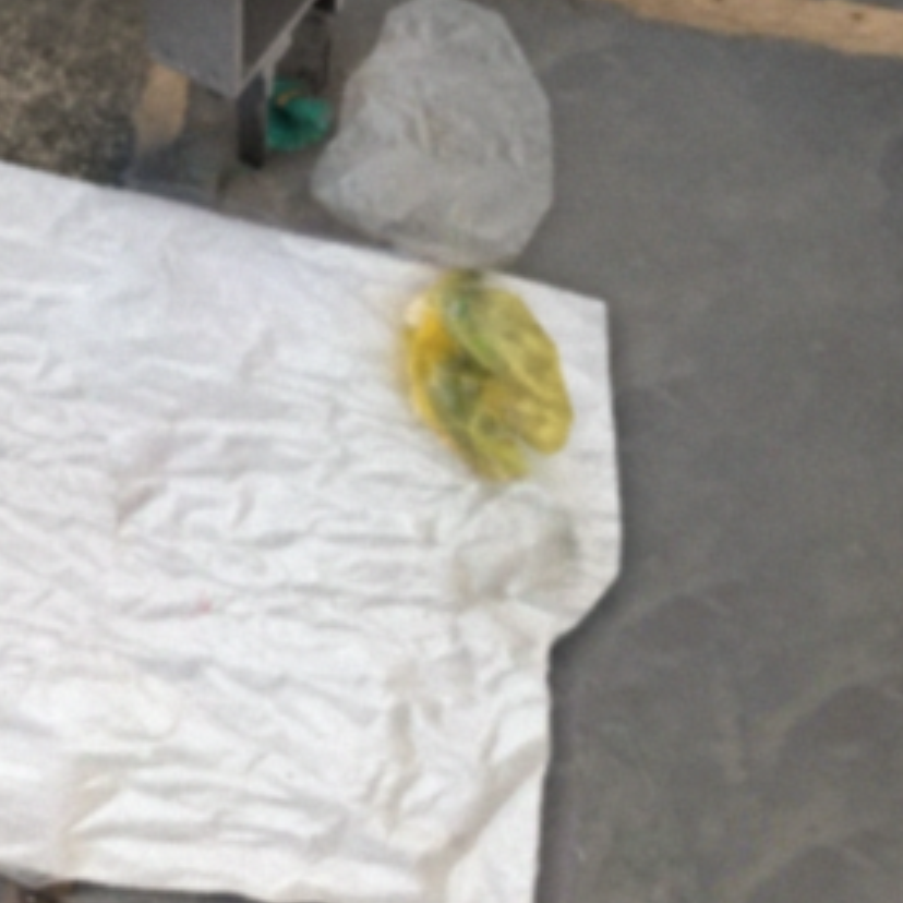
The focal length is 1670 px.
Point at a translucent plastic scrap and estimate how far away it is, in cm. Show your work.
Location: (446, 188)
Edge pixels: (344, 88), (552, 171)
Span in the image = sqrt((552 - 344)**2 + (171 - 88)**2) = 224 px
Physical span ~ 10.8 cm
Distance from the camera = focal length * physical span / span in the image = 1670 * 10.8 / 224 = 80.5 cm
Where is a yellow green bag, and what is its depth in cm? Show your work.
Location: (479, 341)
Edge pixels: (412, 399), (558, 363)
Span in the image = sqrt((558 - 412)**2 + (399 - 363)**2) = 150 px
Physical span ~ 6.7 cm
Distance from the camera = focal length * physical span / span in the image = 1670 * 6.7 / 150 = 74.6 cm
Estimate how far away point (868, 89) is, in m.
0.843
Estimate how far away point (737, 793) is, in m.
0.674
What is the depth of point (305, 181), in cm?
80.9
